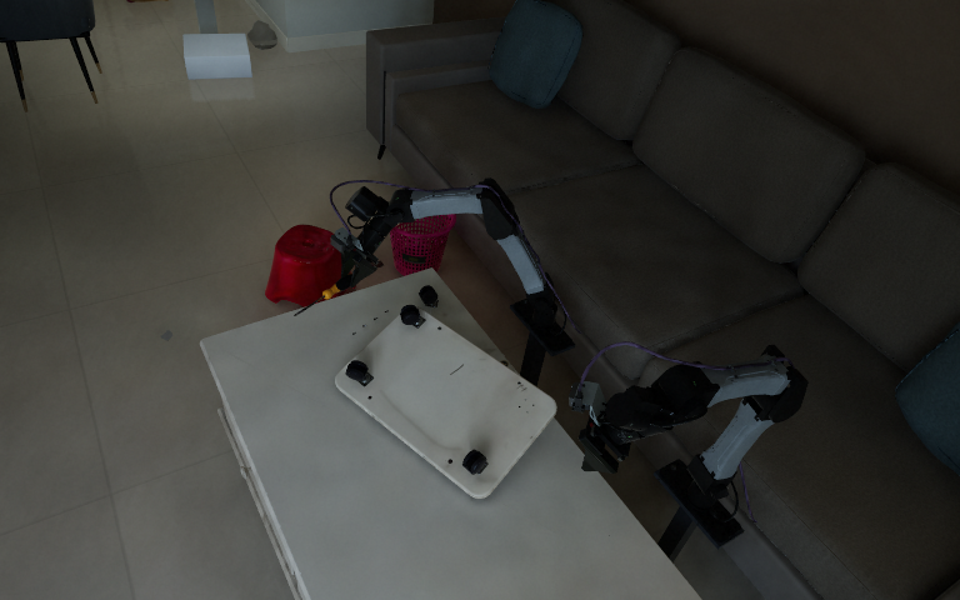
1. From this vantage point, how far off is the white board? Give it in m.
1.59 metres
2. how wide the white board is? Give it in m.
0.30 metres
